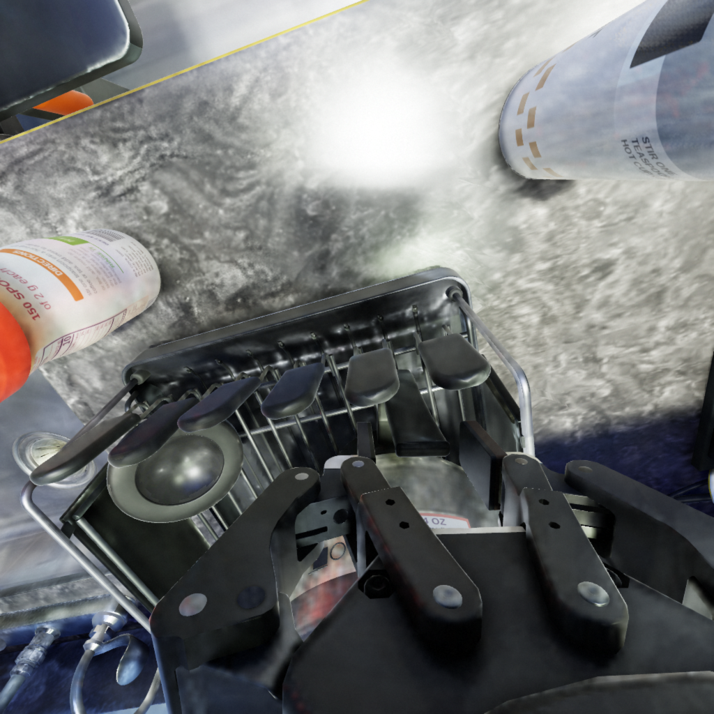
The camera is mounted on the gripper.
From where the picture was taken, the red lidded bottle at 76,270 is about 8.4 inches away.
In the real scene, the spot at pixel 464,655 and the spot at pixel 404,350 are separated by 8.5 inches, point to point.
In camera coordinates, the spot at pixel 642,153 has a depth of 5.7 inches.
Relative to the camera, the spot at pixel 399,123 sits at a depth of 10.0 inches.
In this image, the depth of the spot at pixel 464,655 is roughly 2.4 inches.
The estimated distance from the spot at pixel 341,160 to the red lidded bottle at 76,270 is 7.6 inches.
